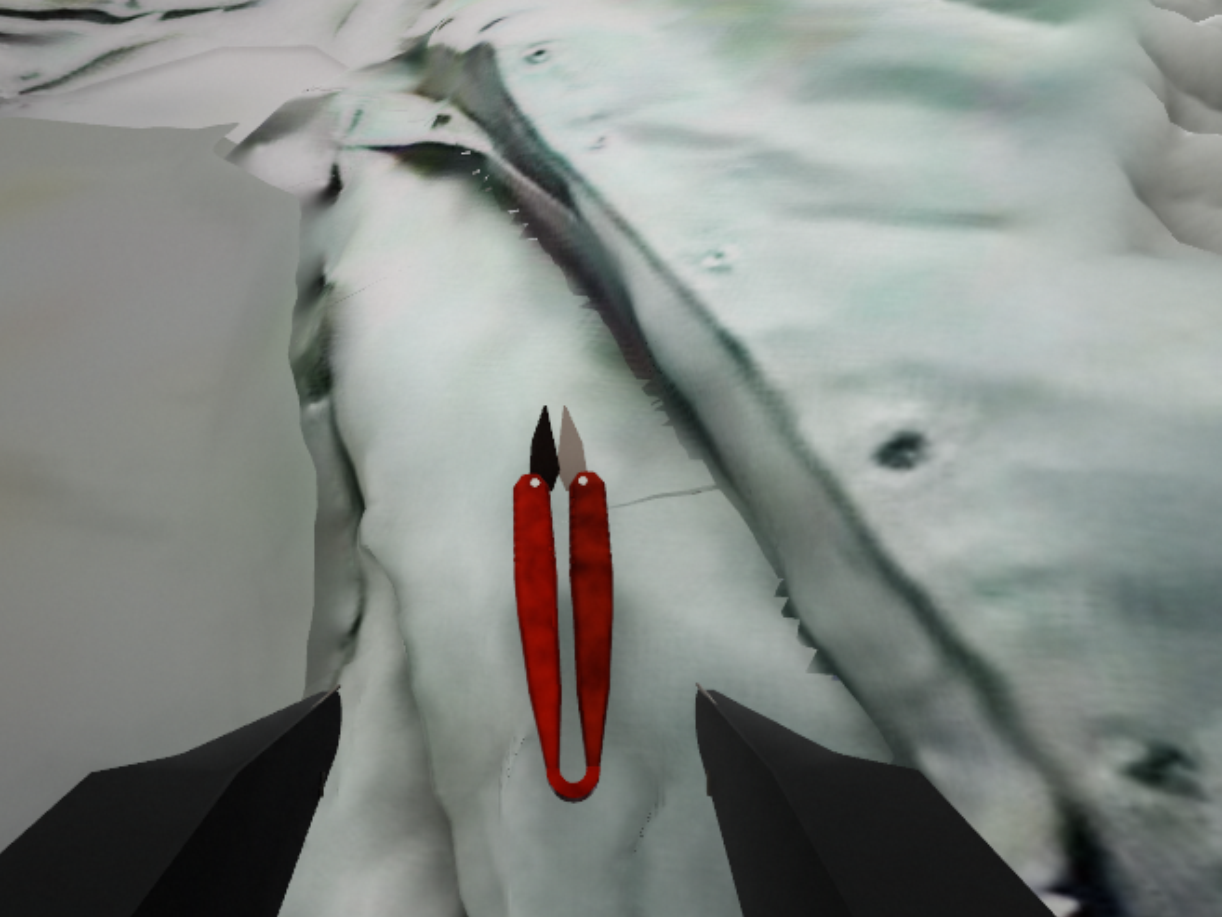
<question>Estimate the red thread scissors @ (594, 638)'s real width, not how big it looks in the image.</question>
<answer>~25 mm</answer>
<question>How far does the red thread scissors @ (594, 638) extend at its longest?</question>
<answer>~107 mm</answer>
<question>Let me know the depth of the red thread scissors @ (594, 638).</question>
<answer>~195 mm</answer>
